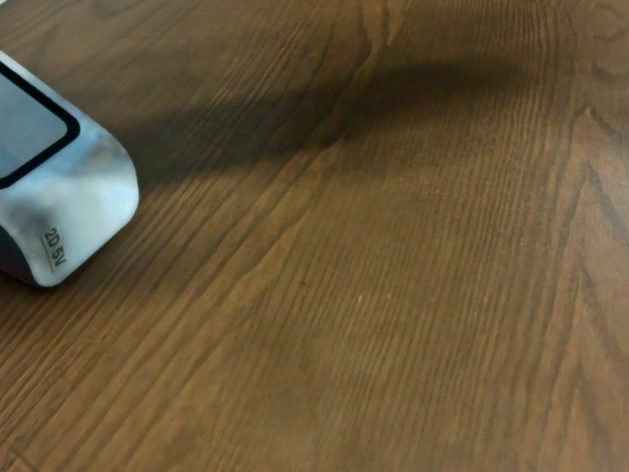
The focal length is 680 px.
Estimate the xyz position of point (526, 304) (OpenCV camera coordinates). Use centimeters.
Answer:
(12.8, 4.2, 40.8)

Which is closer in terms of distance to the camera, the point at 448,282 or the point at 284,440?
the point at 284,440

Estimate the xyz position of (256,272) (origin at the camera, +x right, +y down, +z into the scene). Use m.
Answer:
(-0.036, 0.023, 0.413)

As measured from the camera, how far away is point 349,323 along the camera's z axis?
0.389 metres

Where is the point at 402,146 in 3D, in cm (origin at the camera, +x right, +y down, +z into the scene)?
(6.7, -6.8, 51.3)

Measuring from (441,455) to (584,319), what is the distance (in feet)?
0.436

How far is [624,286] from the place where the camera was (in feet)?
1.390

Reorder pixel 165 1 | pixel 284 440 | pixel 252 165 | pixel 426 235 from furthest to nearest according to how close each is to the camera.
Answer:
pixel 165 1
pixel 252 165
pixel 426 235
pixel 284 440

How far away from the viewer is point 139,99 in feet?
1.756

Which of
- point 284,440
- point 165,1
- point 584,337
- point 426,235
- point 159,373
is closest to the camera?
point 284,440

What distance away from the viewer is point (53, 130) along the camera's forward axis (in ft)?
1.329

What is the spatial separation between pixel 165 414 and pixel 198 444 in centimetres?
2.4

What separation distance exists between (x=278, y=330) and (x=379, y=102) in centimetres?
24.7

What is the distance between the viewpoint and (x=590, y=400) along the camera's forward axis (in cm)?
36.2

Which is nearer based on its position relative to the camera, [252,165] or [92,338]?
[92,338]

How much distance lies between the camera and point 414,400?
0.356 metres

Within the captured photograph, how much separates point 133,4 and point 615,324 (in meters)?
0.510

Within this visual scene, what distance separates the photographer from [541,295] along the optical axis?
414mm

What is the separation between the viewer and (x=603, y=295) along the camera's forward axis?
0.417 m

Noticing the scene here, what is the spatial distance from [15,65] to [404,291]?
271mm

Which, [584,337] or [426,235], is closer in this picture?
[584,337]

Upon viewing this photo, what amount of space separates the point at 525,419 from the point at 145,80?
0.391 metres

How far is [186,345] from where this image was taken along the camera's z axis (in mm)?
372
